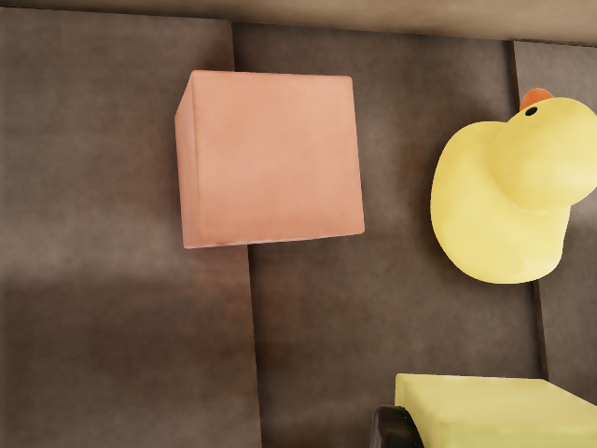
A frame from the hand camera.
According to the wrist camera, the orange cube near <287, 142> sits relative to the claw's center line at 6.4 cm up.
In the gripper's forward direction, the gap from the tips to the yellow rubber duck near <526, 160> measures 3.1 cm.
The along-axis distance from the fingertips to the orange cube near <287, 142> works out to 1.1 cm.
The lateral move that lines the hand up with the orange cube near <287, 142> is 4.1 cm to the left.
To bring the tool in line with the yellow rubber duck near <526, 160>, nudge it right.
